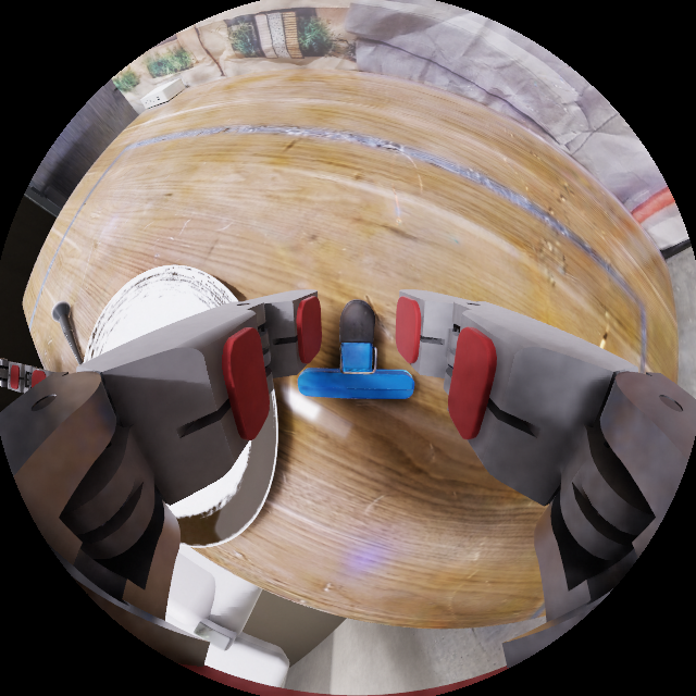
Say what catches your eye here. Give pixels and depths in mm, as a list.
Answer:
- black makeup brush (71,337): 176 mm
- blue clip (361,373): 157 mm

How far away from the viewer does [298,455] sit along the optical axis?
166mm

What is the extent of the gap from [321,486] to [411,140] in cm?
36.1

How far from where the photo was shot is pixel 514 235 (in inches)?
7.45

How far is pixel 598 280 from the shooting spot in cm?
18.1

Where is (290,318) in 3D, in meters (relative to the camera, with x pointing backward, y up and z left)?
(-0.103, 0.013, 0.024)

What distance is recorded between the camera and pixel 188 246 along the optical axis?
0.196m

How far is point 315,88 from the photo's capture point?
0.794 feet

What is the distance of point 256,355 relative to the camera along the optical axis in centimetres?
6.9

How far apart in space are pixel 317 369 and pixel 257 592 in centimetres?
48.7

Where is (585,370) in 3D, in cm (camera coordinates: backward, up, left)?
(-3.1, -0.4, -4.5)

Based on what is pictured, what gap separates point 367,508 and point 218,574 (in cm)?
40.5

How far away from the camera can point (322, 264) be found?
0.187 meters

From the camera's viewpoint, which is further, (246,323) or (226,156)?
(226,156)

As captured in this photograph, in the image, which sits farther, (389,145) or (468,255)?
(389,145)

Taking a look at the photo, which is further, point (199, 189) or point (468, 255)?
point (199, 189)

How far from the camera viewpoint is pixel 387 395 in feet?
0.533

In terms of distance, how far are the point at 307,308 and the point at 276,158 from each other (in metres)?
0.225
